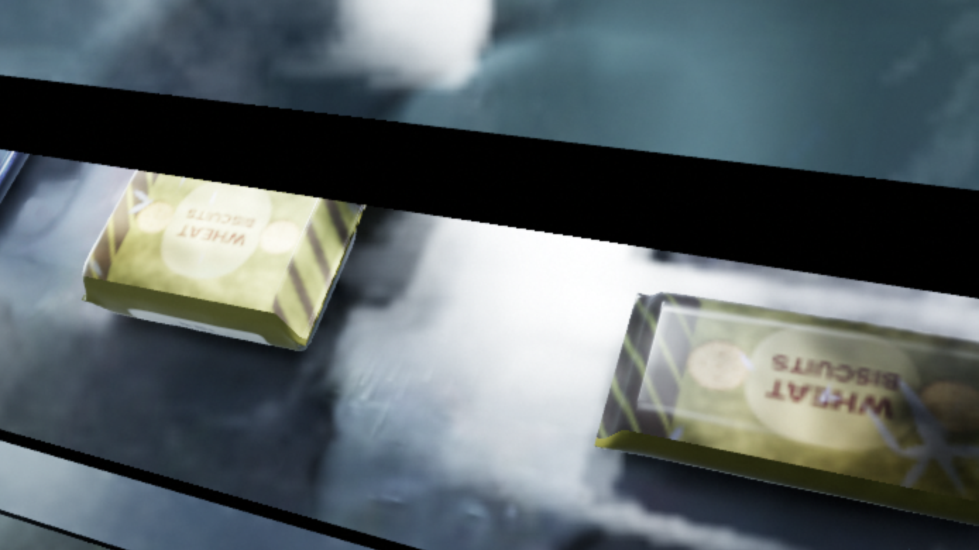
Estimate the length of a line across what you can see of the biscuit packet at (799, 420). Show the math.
True size ≈ 9.8 cm
Opposite edges: (786, 486), (821, 316)
Size in pixels = √((821 − 786)² + (486 − 316)²) = 174 px
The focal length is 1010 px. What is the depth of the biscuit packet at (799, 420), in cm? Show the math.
Depth = focal length × true size / size in pixels = 1010 × 9.8 / 174 = 56.9 cm
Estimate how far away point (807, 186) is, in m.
0.200
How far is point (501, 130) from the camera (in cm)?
21.8
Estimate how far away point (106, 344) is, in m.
0.720
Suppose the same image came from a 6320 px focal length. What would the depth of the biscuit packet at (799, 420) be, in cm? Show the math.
Depth = focal length × true size / size in pixels = 6320 × 9.8 / 174 = 356.0 cm
